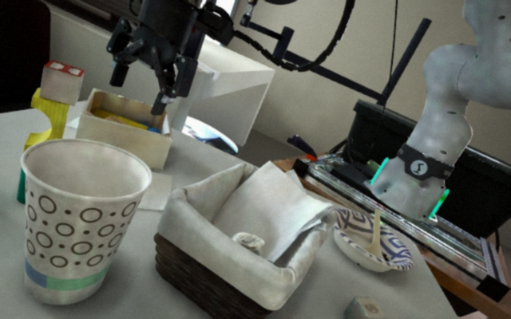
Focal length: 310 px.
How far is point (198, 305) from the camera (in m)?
0.30
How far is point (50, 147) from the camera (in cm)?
24.4
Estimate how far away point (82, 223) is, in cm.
21.2
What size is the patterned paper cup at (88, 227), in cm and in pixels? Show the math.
Actual span ≈ 13.2 cm
Edge pixels: (86, 139), (91, 295)
Span in the image = √((91 − 86)² + (295 − 139)²) = 156 px
